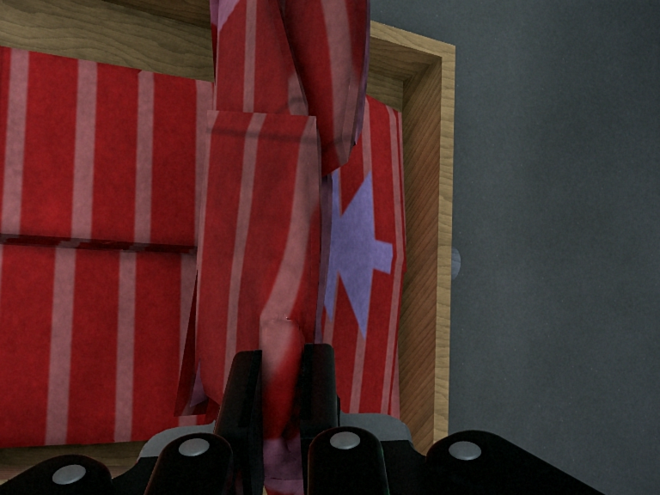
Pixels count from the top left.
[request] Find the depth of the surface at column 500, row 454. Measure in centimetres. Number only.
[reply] 11.0
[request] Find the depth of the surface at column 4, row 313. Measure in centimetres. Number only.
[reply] 27.6
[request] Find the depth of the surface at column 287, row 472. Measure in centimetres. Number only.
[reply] 14.9
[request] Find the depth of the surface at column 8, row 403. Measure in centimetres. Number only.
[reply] 27.2
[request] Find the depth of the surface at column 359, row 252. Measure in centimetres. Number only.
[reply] 32.2
